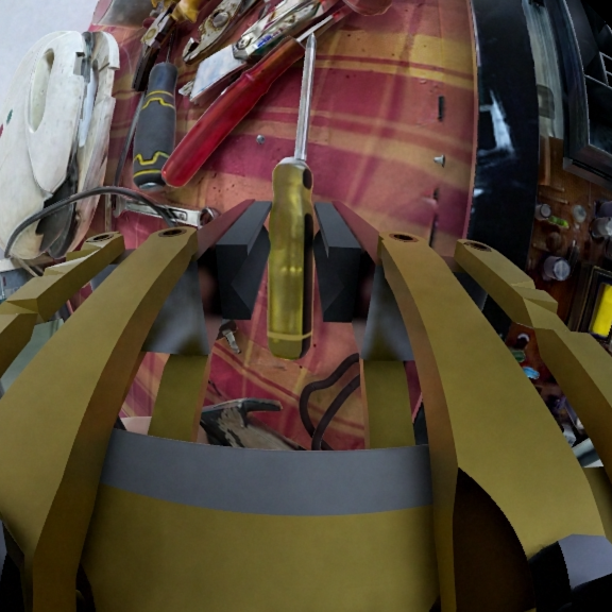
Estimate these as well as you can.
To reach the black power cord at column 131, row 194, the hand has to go left.
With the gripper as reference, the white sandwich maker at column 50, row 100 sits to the left.
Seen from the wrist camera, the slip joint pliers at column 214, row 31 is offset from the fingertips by 6 cm to the left.
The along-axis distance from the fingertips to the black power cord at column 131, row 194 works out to 10 cm.
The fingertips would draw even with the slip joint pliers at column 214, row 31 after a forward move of 10 cm.
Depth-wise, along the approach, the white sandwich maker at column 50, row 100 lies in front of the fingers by 9 cm.
